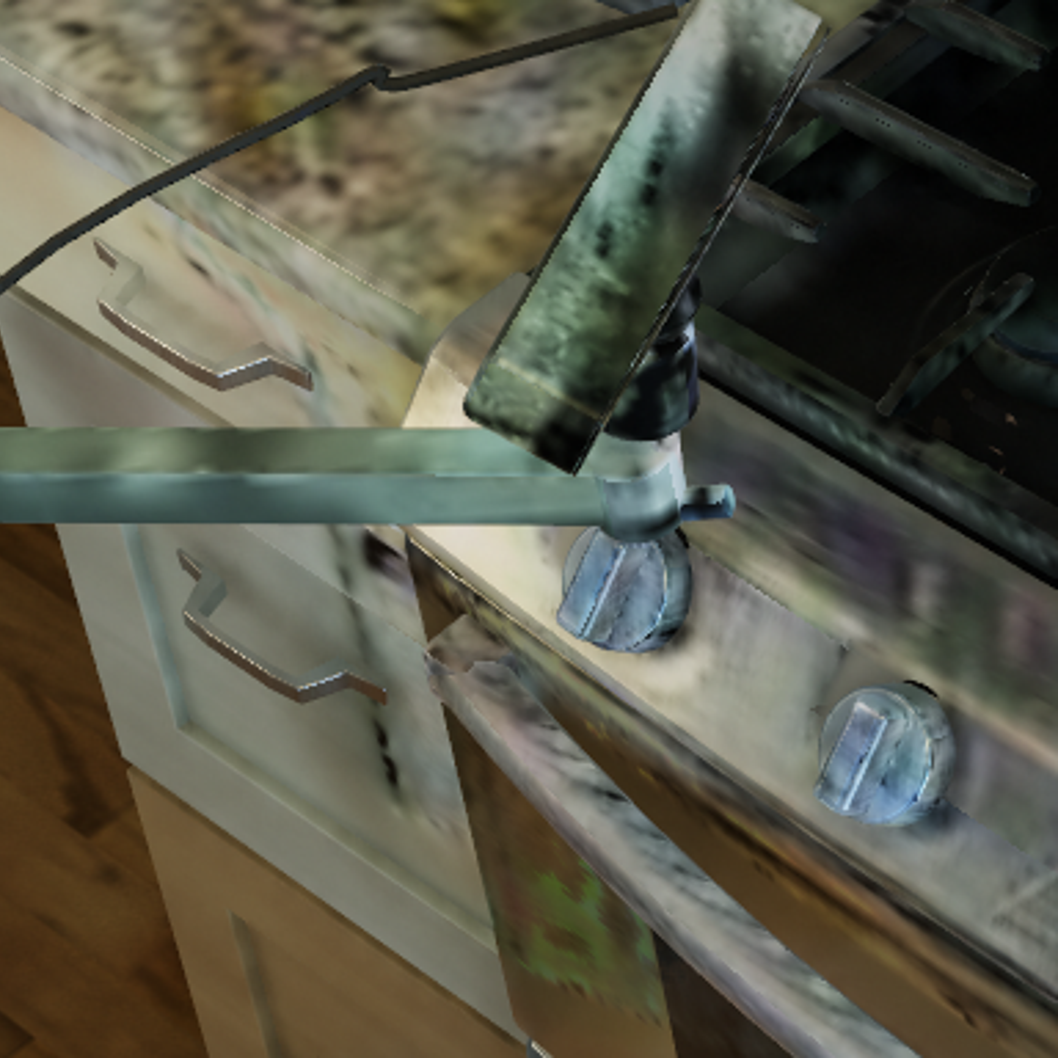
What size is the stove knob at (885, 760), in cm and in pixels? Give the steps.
Physical size: about 4.7 cm
Endpoints: (878, 826), (894, 683)
Size in the image = sqrt((894 - 878)^2 + (826 - 683)^2) = 144 px
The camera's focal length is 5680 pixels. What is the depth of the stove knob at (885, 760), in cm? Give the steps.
Distance from the camera = focal length * physical size / size in the image = 5680 * 4.7 / 144 = 185.4 cm
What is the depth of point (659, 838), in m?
1.959
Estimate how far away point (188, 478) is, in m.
1.597
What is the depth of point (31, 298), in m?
2.383
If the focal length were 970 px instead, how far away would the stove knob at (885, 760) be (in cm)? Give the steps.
Distance from the camera = focal length * physical size / size in the image = 970 * 4.7 / 144 = 31.7 cm
